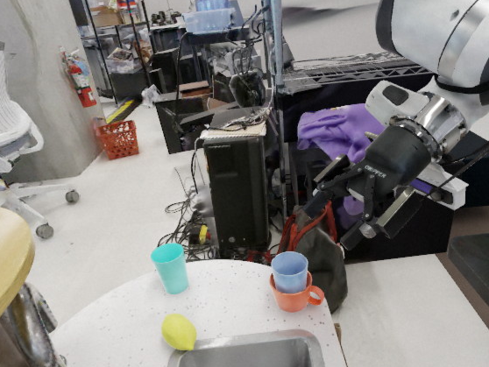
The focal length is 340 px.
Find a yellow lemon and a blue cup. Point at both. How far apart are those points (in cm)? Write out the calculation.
Yellow lemon: at (180, 330), depth ~ 41.9 cm
Blue cup: at (286, 273), depth ~ 48.8 cm
Gap in the image plane ~ 14.3 cm
Depth gap = 48.8 - 41.9 = 6.9 cm
Straight-line distance = sqrt(gap in the image plane**2 + depth gap**2) = sqrt(14.3**2 + 6.9**2) = 15.9 cm
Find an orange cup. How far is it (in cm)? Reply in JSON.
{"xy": [289, 306], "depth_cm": 45.8}
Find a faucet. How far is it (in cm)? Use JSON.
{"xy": [24, 327], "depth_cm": 24.8}
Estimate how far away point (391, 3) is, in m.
0.40
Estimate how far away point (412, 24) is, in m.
0.39
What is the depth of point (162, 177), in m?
2.29
